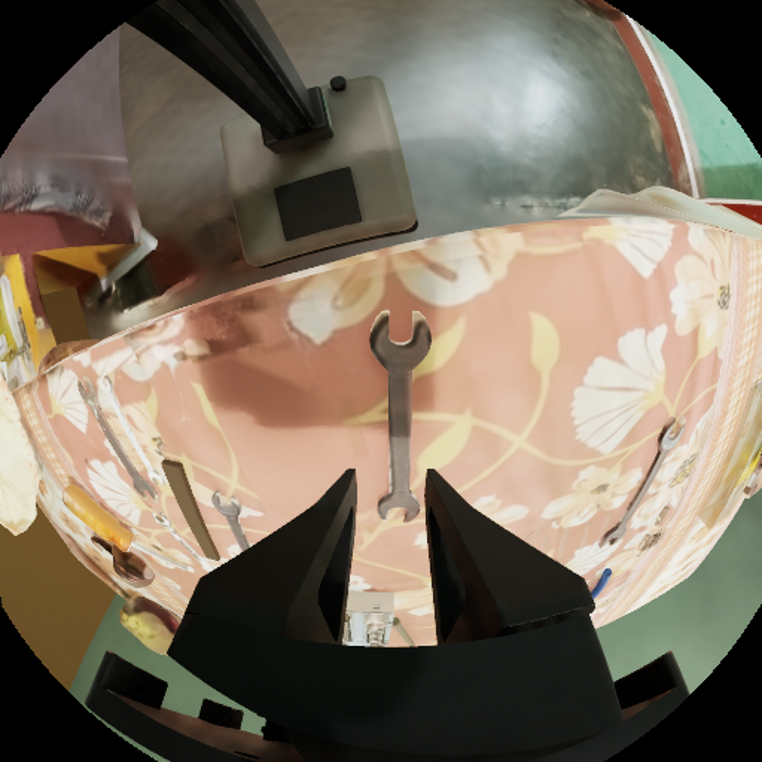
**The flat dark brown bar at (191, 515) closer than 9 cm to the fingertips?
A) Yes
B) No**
B

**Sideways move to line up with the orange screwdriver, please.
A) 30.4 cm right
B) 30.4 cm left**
B

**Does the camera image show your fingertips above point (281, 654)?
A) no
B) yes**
B

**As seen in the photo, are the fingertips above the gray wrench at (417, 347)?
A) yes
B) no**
B

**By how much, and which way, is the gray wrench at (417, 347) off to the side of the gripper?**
1.1 cm right

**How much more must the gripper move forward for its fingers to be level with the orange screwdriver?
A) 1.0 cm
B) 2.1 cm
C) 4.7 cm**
B

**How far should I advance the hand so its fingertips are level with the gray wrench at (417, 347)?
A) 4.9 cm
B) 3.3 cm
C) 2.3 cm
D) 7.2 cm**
B

